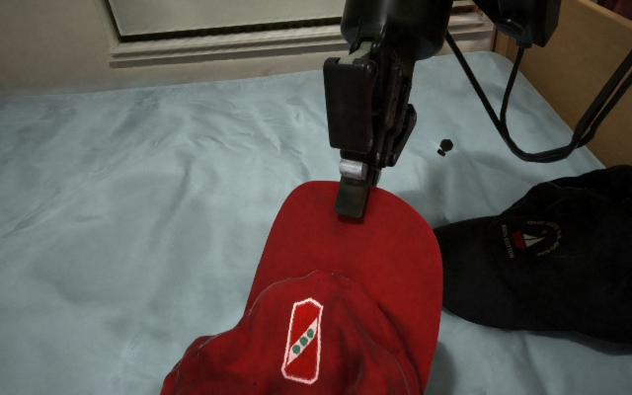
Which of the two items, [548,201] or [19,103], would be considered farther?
[19,103]

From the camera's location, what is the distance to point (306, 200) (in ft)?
1.107

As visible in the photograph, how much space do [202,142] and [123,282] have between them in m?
0.338

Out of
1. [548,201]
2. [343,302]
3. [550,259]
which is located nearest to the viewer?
[343,302]

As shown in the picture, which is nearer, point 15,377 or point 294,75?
point 15,377

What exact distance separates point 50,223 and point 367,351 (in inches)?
22.22

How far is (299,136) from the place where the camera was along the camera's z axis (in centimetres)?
79.0

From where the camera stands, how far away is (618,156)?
674 millimetres

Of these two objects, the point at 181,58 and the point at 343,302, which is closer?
the point at 343,302

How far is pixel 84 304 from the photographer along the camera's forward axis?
1.674 ft

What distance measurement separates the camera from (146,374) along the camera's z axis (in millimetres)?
434

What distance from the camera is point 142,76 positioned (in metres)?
1.535

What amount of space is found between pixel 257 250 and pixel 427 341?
33.7 centimetres

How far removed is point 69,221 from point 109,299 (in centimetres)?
17.6

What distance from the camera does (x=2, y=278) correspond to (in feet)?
1.842

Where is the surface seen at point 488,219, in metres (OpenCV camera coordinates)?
(0.207, 0.027, 0.516)

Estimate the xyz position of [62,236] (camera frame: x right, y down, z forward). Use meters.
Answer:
(-0.358, 0.055, 0.606)

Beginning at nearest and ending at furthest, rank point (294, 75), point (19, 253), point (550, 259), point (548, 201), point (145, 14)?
1. point (550, 259)
2. point (548, 201)
3. point (19, 253)
4. point (294, 75)
5. point (145, 14)

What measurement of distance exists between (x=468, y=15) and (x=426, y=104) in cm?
83.2

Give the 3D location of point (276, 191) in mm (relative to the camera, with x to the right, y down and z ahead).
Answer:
(-61, -10, 672)

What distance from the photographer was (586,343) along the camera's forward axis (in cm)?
41.8

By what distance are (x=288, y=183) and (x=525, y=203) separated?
0.337 meters

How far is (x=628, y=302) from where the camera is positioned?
0.373 m
